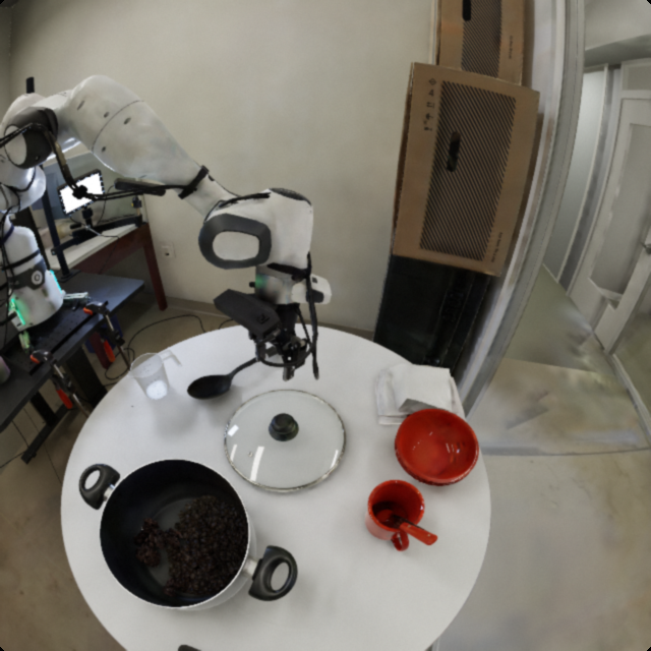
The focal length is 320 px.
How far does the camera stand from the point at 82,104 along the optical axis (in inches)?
10.54

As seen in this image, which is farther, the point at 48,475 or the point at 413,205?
the point at 48,475

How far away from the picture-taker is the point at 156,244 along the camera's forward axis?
1.943 meters

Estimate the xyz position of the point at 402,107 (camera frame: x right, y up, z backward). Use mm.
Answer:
(354, 1007, -1183)

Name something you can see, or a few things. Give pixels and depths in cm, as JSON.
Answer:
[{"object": "carton", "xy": [454, 213], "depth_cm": 74.7}, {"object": "black spoon", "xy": [212, 391], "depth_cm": 69.3}, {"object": "clear measuring cup", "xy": [143, 365], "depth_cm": 66.9}, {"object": "glass lid", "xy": [265, 435], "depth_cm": 57.7}, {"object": "black pot", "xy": [157, 501], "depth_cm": 45.6}, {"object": "folded white towels", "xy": [434, 385], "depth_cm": 69.1}]

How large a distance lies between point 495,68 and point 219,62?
134.8 centimetres

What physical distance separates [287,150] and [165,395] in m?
1.310

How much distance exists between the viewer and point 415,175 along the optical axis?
0.720 m

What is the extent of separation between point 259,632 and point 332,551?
185 millimetres

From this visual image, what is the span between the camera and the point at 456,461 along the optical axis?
537 millimetres

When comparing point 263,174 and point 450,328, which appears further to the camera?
point 263,174

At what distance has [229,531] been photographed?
17.08 inches

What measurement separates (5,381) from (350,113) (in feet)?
5.375

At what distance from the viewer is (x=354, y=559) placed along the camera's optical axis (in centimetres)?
41.4

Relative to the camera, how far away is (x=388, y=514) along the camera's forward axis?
44.3 centimetres

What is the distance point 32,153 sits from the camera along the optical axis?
267mm

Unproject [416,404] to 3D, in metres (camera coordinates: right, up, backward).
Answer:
(0.200, -0.173, -0.659)

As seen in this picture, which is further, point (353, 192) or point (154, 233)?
point (154, 233)
